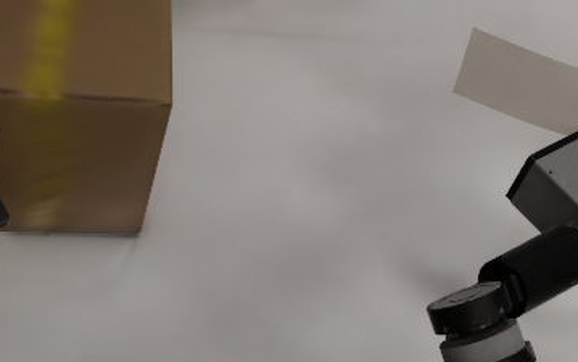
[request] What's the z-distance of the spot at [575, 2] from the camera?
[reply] 2.57 m
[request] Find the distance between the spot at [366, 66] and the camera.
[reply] 2.51 m
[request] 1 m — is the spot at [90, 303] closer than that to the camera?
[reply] No
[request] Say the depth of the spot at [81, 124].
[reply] 2.26 m
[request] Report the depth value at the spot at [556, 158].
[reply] 2.17 m
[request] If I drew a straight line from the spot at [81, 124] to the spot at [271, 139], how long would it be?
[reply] 0.24 m
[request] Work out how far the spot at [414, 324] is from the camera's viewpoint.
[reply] 2.38 m
